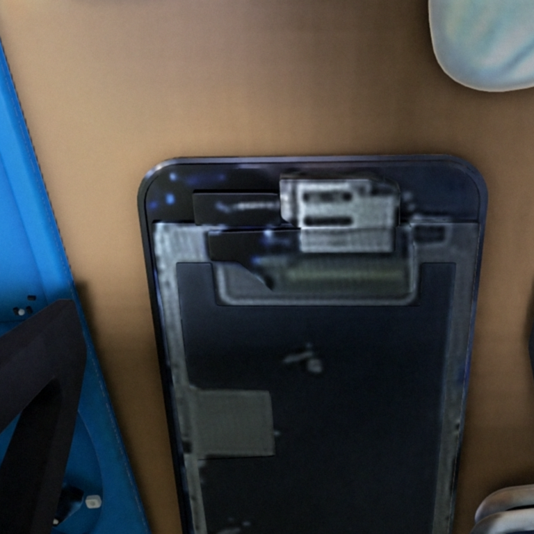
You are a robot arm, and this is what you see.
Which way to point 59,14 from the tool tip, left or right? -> Left.
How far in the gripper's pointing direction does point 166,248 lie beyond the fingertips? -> Roughly 0.010 meters.
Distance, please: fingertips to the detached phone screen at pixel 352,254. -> Roughly 0.015 meters.
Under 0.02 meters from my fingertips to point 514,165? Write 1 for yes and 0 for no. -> 0
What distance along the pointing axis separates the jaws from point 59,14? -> Roughly 0.020 meters.
